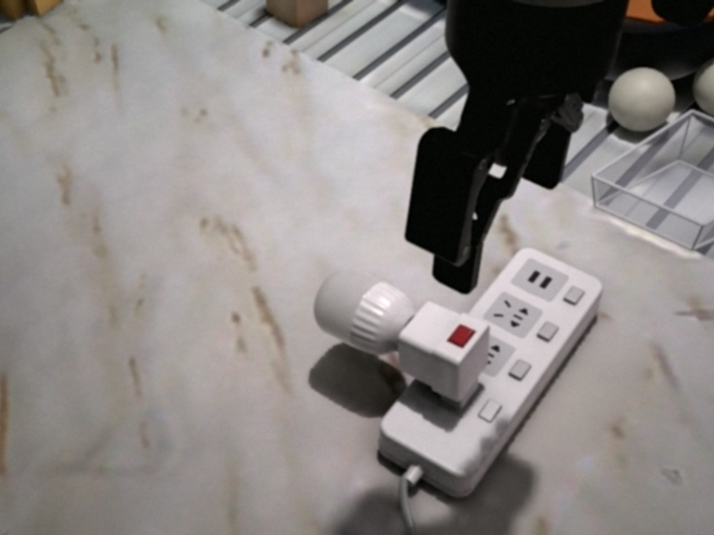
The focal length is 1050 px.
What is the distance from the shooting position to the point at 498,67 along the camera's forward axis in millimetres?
430

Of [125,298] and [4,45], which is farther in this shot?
[4,45]

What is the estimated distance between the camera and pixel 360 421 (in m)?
0.742

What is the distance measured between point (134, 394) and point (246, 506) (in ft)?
0.411

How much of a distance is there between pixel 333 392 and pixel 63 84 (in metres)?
0.440

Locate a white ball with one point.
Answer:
(633,110)

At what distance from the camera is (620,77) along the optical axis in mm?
944

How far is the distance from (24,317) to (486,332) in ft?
1.173

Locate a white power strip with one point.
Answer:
(548, 289)

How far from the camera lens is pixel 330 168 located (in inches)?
36.27

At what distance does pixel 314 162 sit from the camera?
0.927 metres

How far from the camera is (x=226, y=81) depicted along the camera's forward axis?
1003mm

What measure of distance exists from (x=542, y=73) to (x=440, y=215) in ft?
0.240

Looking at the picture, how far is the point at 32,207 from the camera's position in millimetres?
884

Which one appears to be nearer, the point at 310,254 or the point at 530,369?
the point at 530,369

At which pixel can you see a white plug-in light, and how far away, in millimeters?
(457, 361), 665 millimeters

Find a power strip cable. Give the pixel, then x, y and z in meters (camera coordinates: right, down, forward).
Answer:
[403, 487], at (0.030, 0.144, 0.692)

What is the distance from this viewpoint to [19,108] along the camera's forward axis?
0.973 meters

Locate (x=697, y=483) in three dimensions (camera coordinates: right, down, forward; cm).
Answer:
(23.0, 14.6, 71.1)

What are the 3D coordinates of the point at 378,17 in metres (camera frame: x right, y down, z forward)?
(0.023, -0.258, 1.087)
